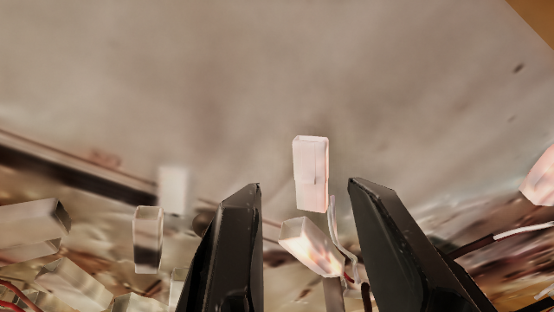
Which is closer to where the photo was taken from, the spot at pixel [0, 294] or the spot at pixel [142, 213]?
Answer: the spot at pixel [142, 213]
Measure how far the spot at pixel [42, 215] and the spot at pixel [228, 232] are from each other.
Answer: 2.7 in
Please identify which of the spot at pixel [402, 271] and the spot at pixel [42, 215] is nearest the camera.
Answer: the spot at pixel [402, 271]
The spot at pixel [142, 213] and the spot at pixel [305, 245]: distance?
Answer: 2.3 in
